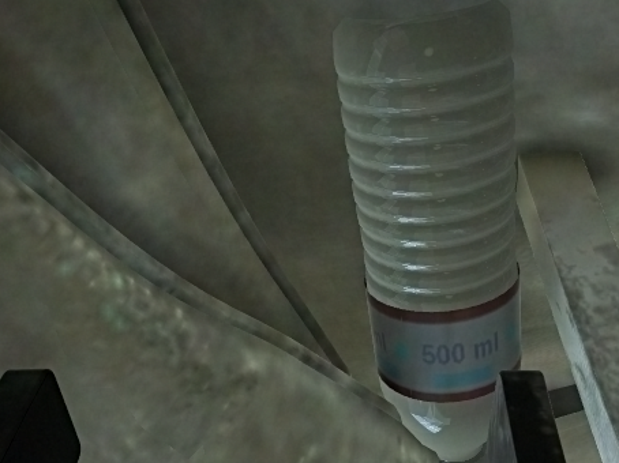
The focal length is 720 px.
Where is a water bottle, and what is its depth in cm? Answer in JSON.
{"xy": [419, 174], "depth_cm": 23.5}
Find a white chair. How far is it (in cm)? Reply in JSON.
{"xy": [612, 358], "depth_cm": 26.3}
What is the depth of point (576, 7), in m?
0.237
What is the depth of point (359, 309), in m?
0.430
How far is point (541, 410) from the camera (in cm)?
10.6
